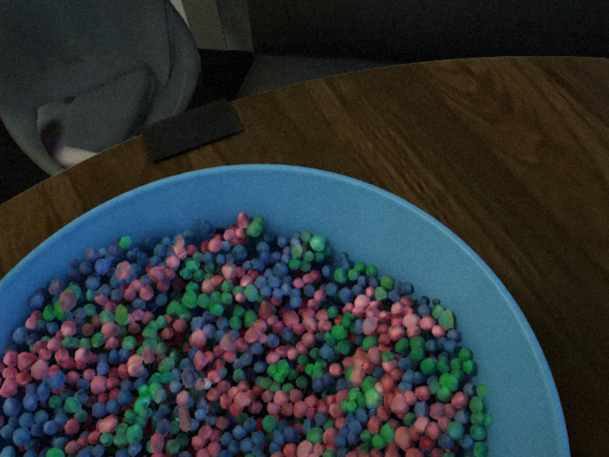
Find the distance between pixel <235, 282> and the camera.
~21.1 centimetres
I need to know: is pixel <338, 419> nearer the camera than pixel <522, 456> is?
No
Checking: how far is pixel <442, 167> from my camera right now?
~28.2 centimetres
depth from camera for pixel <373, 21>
~124.1 centimetres
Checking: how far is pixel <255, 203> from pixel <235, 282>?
~3.0 centimetres
